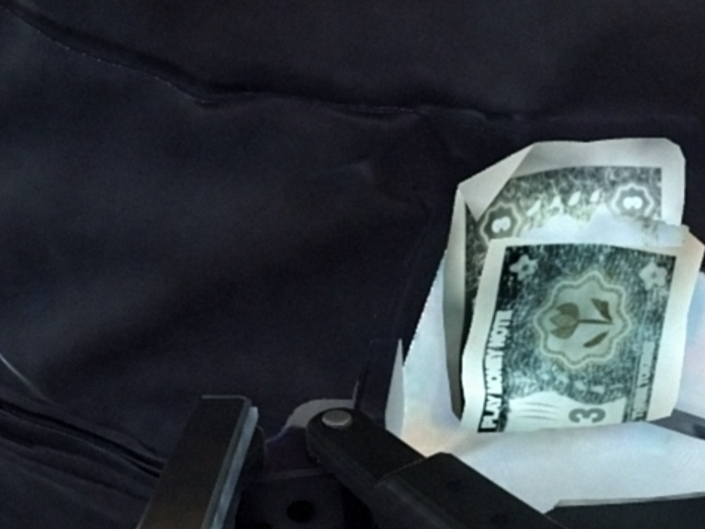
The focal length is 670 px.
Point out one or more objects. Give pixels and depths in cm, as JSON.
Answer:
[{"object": "dollar bill", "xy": [601, 296], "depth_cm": 18.5}]

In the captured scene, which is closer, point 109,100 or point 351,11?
point 351,11

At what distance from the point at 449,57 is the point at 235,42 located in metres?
0.058

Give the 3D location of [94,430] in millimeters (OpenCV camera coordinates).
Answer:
(-107, 69, 259)

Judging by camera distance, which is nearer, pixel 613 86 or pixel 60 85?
pixel 613 86

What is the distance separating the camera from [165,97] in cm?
18.9

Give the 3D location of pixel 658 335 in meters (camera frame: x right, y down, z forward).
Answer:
(0.091, 0.023, 0.186)

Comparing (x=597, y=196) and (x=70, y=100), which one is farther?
(x=70, y=100)

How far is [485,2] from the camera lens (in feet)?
0.562

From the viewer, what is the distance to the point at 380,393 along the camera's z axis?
0.418 ft

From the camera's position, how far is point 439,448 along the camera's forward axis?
225 millimetres

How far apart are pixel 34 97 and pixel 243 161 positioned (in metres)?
0.076

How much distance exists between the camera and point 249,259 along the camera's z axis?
0.663 feet

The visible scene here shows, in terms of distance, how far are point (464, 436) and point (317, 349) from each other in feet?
0.190

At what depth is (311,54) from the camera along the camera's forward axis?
0.172 metres

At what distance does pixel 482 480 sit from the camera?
8.7 centimetres

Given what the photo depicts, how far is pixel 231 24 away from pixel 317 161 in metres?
0.045

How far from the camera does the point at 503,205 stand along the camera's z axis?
0.181 meters
